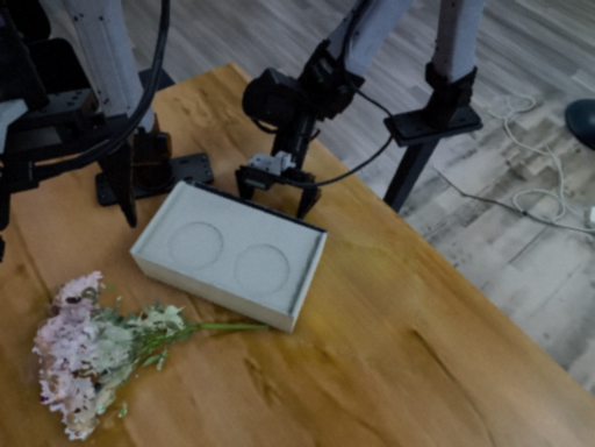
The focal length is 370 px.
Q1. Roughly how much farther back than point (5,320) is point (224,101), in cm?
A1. About 27.1 centimeters.

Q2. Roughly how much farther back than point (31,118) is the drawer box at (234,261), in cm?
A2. About 30.9 centimeters.

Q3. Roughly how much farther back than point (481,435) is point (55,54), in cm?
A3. About 56.2 centimeters.

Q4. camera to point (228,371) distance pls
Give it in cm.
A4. About 50.9 centimeters.

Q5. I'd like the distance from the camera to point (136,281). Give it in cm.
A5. About 56.7 centimeters.

